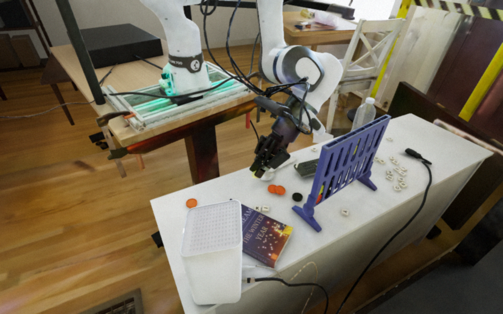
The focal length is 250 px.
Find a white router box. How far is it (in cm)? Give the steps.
Pixel: (218, 229)
Edges: (182, 262), (242, 249)
Apparent size = sqrt((242 - 182)**2 + (262 - 249)**2) = 61 px
Actual size ~ 10.1 cm
Distance from the camera = focal length * actual size / apparent size = 250 * 10.1 / 61 = 41.4 cm
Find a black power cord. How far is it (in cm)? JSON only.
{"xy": [417, 155], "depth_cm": 91.6}
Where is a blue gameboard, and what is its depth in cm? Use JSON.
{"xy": [337, 148], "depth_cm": 57.0}
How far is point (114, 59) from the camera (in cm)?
126.4
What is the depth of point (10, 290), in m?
1.113
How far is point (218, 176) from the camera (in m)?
1.224
